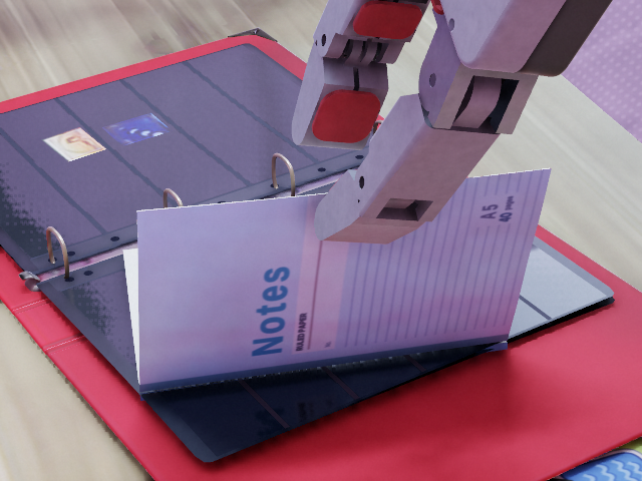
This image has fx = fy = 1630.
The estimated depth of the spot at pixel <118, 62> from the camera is 4.1ft.
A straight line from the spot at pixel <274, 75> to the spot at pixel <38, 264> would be 1.0ft long.
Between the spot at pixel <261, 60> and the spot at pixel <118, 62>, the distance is 0.4ft.
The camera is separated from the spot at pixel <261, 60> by 4.1ft.
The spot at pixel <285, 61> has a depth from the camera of 4.1ft.
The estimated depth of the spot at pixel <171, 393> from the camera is 2.9ft.
